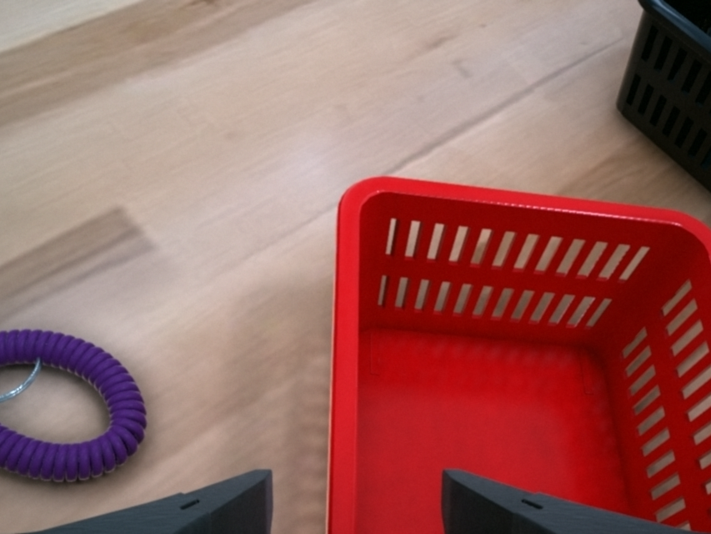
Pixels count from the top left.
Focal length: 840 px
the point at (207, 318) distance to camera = 0.274 m
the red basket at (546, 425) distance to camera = 0.268 m
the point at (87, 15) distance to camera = 0.349 m
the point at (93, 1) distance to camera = 0.355 m
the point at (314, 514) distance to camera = 0.242 m
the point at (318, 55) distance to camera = 0.358 m
